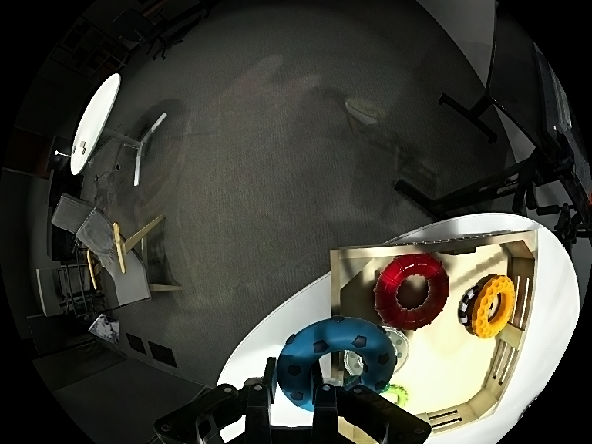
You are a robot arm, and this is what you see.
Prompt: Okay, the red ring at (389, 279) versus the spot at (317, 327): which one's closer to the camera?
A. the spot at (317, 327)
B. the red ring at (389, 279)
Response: A. the spot at (317, 327)

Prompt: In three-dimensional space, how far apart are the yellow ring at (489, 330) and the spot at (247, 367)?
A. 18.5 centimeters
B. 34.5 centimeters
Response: B. 34.5 centimeters

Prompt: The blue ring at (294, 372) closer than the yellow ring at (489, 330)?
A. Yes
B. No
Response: A. Yes

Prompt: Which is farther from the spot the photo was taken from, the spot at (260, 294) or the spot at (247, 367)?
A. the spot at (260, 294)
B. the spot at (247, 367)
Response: A. the spot at (260, 294)

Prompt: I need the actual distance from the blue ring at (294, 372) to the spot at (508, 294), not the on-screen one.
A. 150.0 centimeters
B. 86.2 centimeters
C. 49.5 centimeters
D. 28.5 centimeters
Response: D. 28.5 centimeters

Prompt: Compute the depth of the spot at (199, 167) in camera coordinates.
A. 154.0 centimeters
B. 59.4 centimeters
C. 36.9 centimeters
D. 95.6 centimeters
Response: A. 154.0 centimeters

